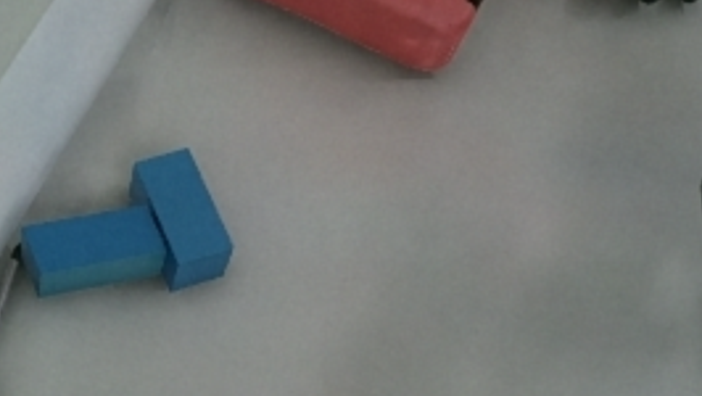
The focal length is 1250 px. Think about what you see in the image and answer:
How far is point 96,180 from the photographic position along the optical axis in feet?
2.784

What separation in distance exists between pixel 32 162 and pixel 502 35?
405 mm

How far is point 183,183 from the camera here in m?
0.816

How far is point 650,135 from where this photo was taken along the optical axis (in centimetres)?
99.1

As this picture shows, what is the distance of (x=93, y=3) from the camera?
0.775 m

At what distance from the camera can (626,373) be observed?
86.9 centimetres

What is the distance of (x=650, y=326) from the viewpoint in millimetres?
895

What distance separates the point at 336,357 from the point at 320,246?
85mm

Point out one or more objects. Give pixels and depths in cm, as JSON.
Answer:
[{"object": "blue block", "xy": [188, 236], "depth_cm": 79.5}]

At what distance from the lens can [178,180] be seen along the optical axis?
81.6 cm

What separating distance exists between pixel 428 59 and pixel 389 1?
5.8 cm

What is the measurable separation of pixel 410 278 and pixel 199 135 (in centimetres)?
18.1

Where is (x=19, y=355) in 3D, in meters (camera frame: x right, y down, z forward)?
(-0.208, 0.098, 0.767)

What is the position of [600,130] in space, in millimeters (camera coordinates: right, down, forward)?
(190, -51, 981)

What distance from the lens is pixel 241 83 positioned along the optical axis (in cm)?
92.3
